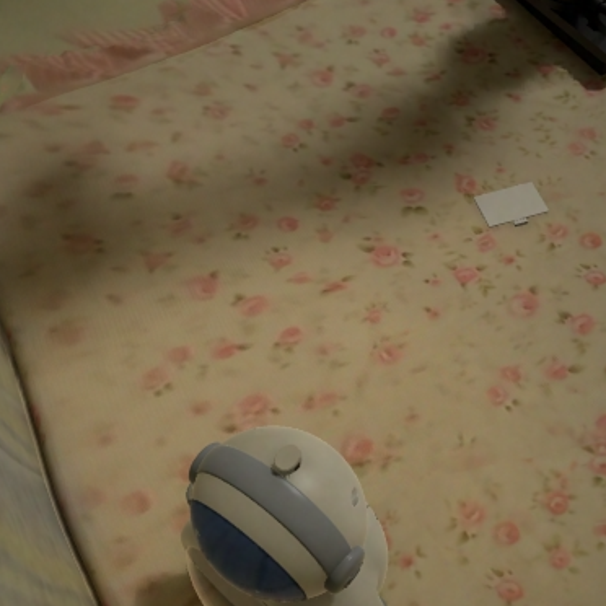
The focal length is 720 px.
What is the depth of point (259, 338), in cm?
59.7
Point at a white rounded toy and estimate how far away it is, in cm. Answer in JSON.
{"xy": [321, 554], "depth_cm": 34.3}
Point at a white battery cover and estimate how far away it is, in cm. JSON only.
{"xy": [499, 204], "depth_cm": 64.2}
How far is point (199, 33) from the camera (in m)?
0.781
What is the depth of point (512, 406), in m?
0.549
